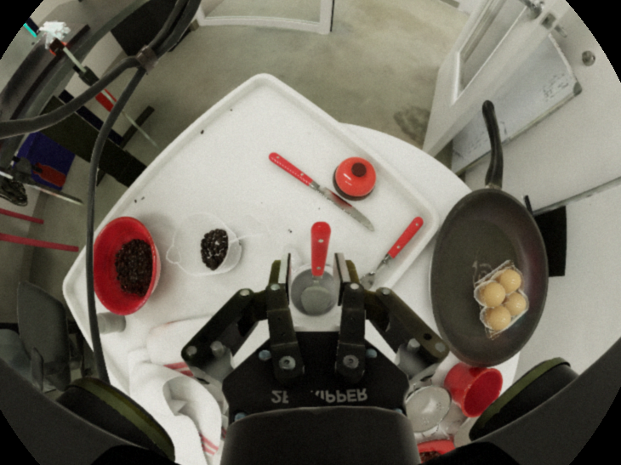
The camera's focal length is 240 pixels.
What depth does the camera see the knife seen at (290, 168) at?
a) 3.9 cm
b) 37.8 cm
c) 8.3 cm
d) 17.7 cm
b
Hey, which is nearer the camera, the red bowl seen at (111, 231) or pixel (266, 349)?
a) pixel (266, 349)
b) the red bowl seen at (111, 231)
a
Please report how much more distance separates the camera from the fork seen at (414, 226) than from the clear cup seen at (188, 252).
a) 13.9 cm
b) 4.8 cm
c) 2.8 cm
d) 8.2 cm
b
